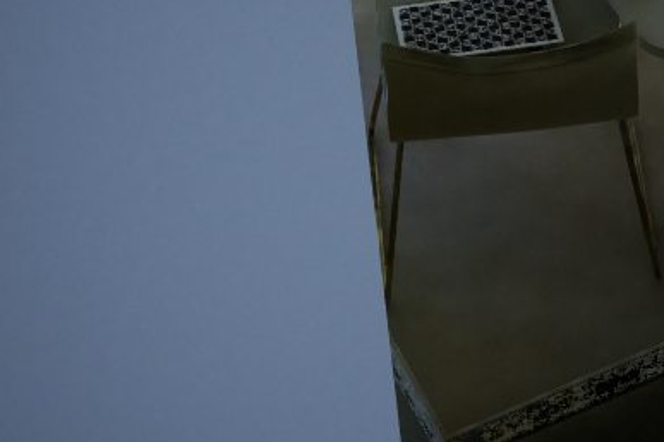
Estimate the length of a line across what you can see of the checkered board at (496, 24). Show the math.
Physical span: about 29.8 cm
Edge pixels: (398, 38), (555, 16)
Apparent span = sqrt((555 - 398)^2 + (38 - 16)^2) = 159 px
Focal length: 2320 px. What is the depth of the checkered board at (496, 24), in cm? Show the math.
Distance = focal length * physical span / apparent span = 2320 * 29.8 / 159 = 434.8 cm
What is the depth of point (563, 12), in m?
4.417
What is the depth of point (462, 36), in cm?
433.1
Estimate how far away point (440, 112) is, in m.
4.117
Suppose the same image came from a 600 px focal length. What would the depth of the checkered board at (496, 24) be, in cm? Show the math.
Distance = focal length * physical span / apparent span = 600 * 29.8 / 159 = 112.5 cm
